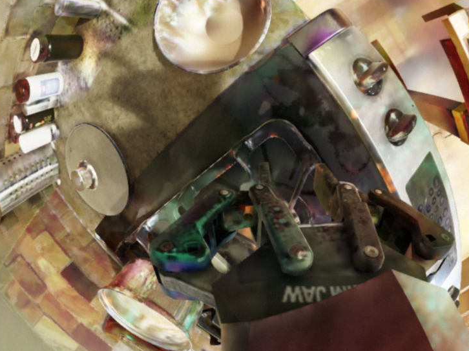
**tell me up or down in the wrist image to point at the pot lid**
down

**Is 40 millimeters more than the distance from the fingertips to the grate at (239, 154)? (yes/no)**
no

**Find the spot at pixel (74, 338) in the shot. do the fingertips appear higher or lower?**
higher

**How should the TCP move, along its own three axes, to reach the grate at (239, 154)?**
left: 42 millimeters, down: 11 millimeters, forward: 71 millimeters

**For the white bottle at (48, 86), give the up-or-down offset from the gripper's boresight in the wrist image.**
up: 98 millimeters

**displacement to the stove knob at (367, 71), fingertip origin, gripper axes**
right: 104 millimeters, up: 89 millimeters, forward: 99 millimeters

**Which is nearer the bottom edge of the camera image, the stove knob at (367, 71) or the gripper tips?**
the gripper tips

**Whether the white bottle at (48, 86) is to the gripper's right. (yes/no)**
no

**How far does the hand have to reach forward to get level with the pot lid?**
roughly 149 millimeters

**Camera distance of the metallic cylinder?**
roughly 178 millimeters

